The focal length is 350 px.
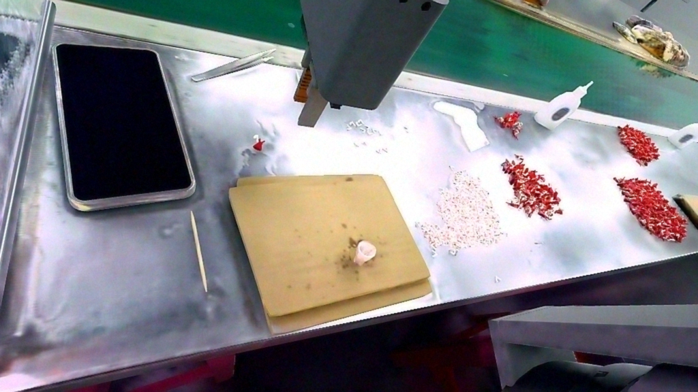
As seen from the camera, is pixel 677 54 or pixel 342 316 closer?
pixel 342 316

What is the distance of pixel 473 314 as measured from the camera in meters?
1.345

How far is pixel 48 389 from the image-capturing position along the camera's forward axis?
199 millimetres

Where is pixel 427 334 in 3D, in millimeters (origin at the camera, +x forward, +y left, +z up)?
(1217, -273, -481)

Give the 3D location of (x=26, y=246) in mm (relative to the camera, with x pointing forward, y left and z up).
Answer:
(223, 204, -32)

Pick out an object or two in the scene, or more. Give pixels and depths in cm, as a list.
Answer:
- black smartphone [131, 128]: 28.4 cm
- metal tweezers [257, 58]: 39.7 cm

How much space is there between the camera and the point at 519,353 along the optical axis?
12.9cm

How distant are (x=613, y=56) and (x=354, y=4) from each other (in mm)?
1358

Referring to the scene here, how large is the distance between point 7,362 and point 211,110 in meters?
0.237

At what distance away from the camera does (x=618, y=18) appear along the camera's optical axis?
1.589 metres

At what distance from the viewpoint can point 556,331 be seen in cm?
10.5

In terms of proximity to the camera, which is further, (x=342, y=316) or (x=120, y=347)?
(x=342, y=316)

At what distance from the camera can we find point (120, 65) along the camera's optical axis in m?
0.312

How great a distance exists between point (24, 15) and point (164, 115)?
0.361ft

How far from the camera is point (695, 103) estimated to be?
4.309 feet

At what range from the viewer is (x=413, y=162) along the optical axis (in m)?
0.428

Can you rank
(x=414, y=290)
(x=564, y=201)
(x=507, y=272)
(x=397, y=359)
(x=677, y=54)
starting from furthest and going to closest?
(x=677, y=54) → (x=397, y=359) → (x=564, y=201) → (x=507, y=272) → (x=414, y=290)

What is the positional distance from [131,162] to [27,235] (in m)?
0.078
